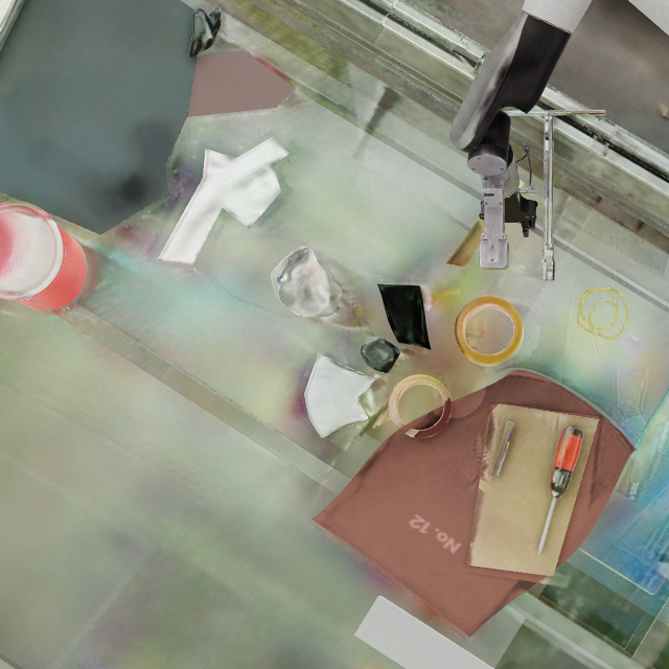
* **distance camera to the red container at (19, 244) (m):** 3.15
* **which farther the white paper cutout at (226, 179) or pixel (556, 39):** white paper cutout at (226, 179)
* **line length the reddish-brown panel at (230, 90) to the dark grey sheet at (113, 71) (m):** 0.20
